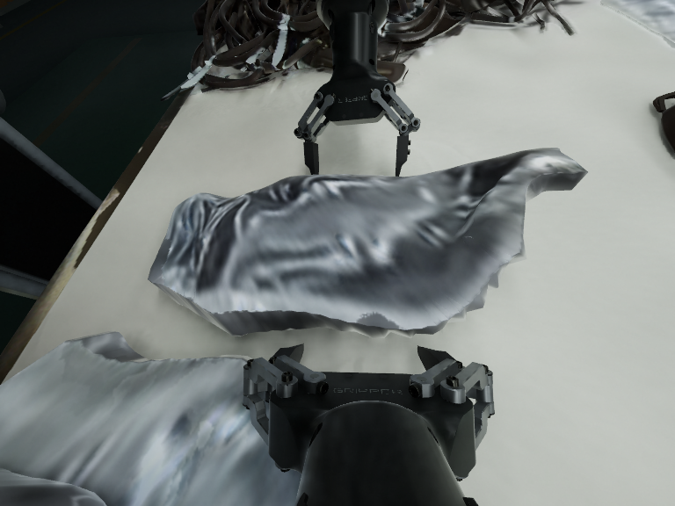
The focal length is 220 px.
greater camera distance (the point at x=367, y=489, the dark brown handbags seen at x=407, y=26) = The dark brown handbags seen at x=407, y=26.
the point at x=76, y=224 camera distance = 426 millimeters.
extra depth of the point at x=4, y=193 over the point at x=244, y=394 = 191 millimeters.
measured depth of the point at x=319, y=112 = 256 millimeters.
